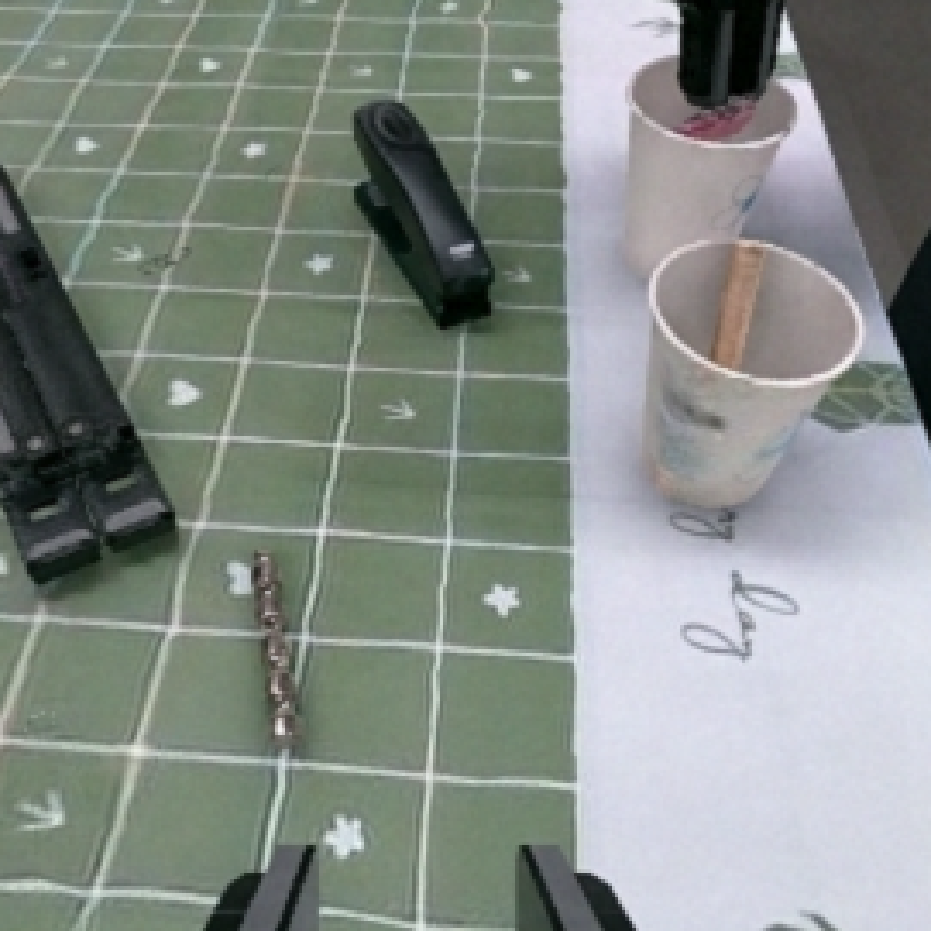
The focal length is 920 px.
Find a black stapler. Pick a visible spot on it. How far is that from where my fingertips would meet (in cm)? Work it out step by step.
Where the fingertips would meet: at (418, 914), depth ~ 15.4 cm
Black stapler: at (458, 286), depth ~ 41.9 cm
Ahead = object depth - fingertip depth = 41.9 - 15.4 = 26.5 cm
Right of the fingertips ~ 2.1 cm
Down from the fingertips ~ -18.2 cm
Distance = sqrt(ahead**2 + right**2 + down**2) = sqrt(26.5**2 + 2.1**2 + (-18.2)**2) = 32.2 cm
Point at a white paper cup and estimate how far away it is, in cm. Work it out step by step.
Location: (692, 417)
Edge pixels: (646, 369), (831, 381)
Apparent span = sqrt((831 - 646)**2 + (381 - 369)**2) = 185 px
Physical span ~ 6.3 cm
Distance from the camera = focal length * physical span / apparent span = 920 * 6.3 / 185 = 31.3 cm
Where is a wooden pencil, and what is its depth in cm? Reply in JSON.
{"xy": [740, 304], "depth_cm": 34.4}
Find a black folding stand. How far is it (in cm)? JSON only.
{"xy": [8, 448], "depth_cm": 37.2}
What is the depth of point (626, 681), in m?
0.33
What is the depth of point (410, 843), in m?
0.29
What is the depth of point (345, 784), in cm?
30.6
